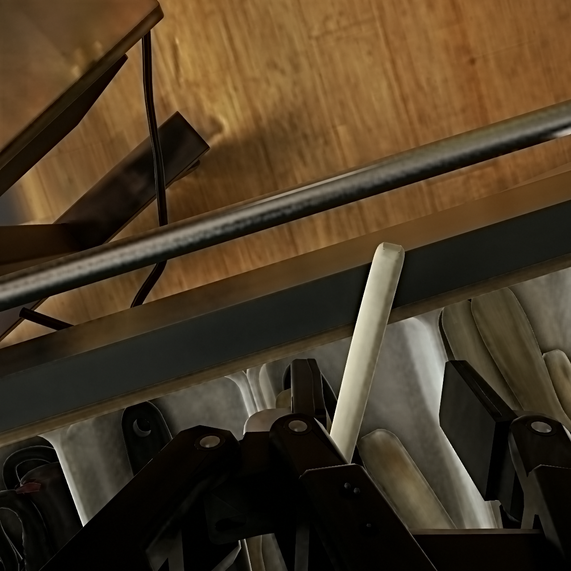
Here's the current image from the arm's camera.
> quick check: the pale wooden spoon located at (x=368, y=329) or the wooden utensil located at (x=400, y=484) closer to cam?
That's the pale wooden spoon.
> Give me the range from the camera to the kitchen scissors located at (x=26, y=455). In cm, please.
It's roughly 29.8 centimetres from the lens.
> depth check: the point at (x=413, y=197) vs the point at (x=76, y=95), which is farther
The point at (x=413, y=197), by depth.
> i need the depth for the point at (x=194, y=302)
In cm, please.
It's about 25.9 centimetres away.
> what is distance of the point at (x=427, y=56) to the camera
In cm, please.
Roughly 103.1 centimetres.
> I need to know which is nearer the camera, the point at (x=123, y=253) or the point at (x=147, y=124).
The point at (x=123, y=253) is closer.
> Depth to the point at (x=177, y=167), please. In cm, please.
88.2 centimetres or so.
